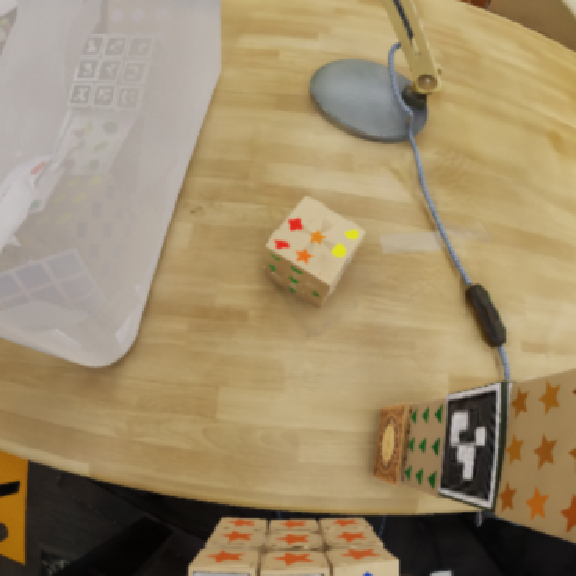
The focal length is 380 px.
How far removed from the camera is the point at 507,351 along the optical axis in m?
0.314

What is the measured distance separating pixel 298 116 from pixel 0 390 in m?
0.418

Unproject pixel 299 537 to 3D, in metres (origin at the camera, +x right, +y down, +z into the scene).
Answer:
(0.004, 0.080, 0.102)

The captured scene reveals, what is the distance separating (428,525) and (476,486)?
1002mm

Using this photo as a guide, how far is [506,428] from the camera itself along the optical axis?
0.413ft

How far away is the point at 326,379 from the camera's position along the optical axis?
0.970ft

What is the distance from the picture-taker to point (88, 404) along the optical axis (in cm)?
27.4

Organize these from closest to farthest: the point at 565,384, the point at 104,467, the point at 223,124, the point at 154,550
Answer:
the point at 565,384 → the point at 104,467 → the point at 223,124 → the point at 154,550

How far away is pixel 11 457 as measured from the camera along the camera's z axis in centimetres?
85.3

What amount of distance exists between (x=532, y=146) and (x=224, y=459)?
53.6cm

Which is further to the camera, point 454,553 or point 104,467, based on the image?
point 454,553

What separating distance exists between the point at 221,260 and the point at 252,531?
24.8 cm

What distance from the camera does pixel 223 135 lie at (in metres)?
0.381

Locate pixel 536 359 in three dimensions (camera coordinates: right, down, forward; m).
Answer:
(0.247, 0.065, 0.313)

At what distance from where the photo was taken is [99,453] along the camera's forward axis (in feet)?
0.854

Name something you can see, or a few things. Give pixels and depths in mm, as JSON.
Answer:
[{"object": "desk lamp", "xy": [373, 100], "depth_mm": 399}, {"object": "lamp cord switch", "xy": [486, 326], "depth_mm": 304}, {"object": "puzzle box", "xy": [390, 424], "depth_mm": 256}, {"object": "wooden cube", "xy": [302, 266], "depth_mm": 268}]

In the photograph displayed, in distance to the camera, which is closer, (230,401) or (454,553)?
(230,401)

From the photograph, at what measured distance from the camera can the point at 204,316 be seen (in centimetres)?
30.8
